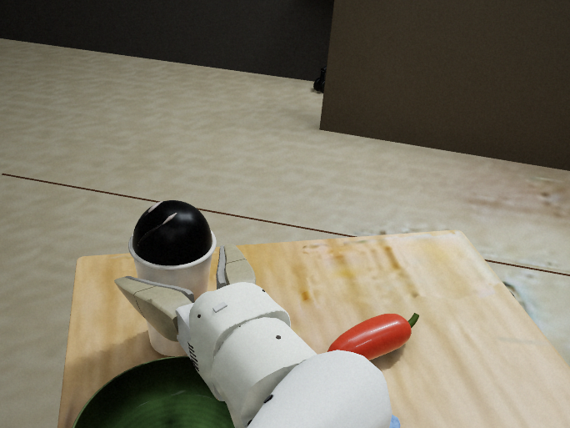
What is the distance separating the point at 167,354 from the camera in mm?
700

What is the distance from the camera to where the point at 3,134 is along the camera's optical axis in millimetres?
2107

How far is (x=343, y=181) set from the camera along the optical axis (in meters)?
2.009

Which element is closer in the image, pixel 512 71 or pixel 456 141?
pixel 512 71

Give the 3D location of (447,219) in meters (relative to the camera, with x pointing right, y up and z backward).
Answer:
(0.508, -0.018, -1.855)

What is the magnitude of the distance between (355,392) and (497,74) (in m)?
1.923

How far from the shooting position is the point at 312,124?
2373 mm

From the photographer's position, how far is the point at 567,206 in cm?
198.0

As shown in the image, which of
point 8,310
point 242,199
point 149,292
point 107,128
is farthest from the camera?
point 107,128

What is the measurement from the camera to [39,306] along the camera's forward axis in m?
1.406

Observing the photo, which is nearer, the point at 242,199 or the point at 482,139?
the point at 242,199

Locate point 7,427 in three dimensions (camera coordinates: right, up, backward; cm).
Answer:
(-52.2, -40.2, -113.2)

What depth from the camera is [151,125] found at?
2258 millimetres

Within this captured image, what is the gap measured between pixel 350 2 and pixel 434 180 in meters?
0.687

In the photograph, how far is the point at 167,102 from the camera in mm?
2452

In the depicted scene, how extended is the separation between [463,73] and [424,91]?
0.493 feet

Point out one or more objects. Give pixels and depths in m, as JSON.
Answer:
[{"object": "red pepper", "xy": [369, 344], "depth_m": 0.690}]

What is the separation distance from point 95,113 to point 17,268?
95.9 cm
